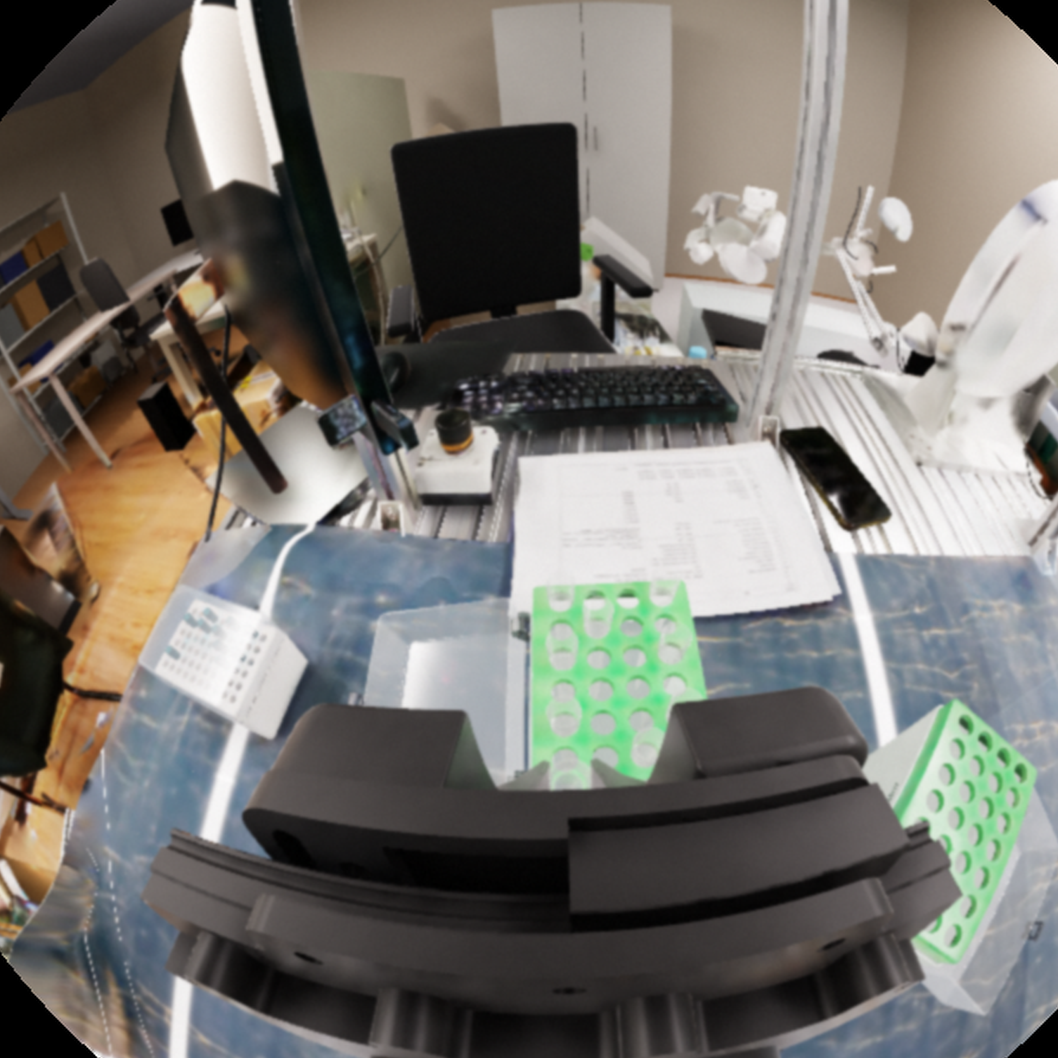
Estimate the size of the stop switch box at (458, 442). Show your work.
True size ~ 9.9 cm
Endpoints: (458, 408), (458, 505)
Size in the image = 505 - 408 = 97 px
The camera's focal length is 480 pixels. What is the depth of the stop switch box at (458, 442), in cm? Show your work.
Depth = focal length * true size / size in the image = 480 * 9.9 / 97 = 49.0 cm
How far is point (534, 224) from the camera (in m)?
1.13
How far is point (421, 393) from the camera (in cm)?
63.0
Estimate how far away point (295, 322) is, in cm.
22.8
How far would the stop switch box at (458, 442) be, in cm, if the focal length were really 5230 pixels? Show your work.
Depth = focal length * true size / size in the image = 5230 * 9.9 / 97 = 533.8 cm
